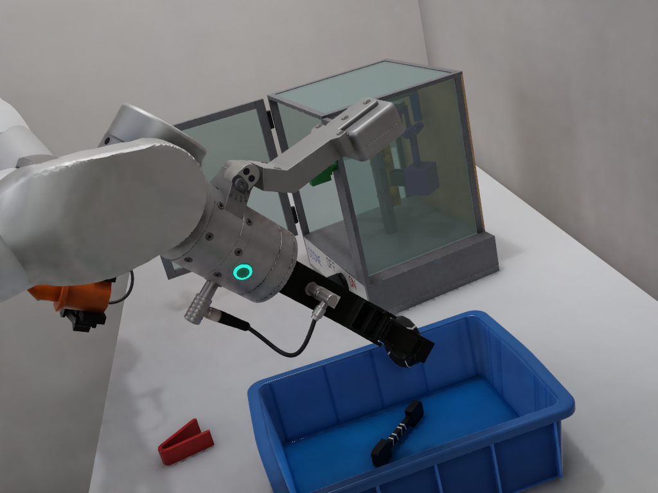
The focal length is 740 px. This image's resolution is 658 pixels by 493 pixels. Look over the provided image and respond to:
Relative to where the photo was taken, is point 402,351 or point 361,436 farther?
point 361,436

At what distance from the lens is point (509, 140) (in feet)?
3.70

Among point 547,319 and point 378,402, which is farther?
point 547,319

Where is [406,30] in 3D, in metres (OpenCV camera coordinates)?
(0.150, -0.418, 1.423)

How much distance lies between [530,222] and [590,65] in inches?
11.05

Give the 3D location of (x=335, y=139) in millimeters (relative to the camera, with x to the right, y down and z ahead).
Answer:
(4, -72, 496)

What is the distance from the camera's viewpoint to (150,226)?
1.353ft

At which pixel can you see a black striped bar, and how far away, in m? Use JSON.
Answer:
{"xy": [411, 411], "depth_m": 0.682}

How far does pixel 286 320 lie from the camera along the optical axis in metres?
0.94

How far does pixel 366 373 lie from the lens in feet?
2.32

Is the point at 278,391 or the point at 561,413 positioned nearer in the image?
the point at 561,413

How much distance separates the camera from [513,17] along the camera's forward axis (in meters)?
0.99

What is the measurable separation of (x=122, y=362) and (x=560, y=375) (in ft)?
1.75

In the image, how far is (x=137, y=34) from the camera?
1341 mm

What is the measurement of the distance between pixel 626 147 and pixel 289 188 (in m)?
0.46

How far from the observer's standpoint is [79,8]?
1.31 meters

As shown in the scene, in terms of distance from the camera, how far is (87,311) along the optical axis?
606mm

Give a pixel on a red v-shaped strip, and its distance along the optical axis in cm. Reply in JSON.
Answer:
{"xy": [173, 448], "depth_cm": 71.7}

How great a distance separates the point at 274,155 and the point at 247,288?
20.84 inches
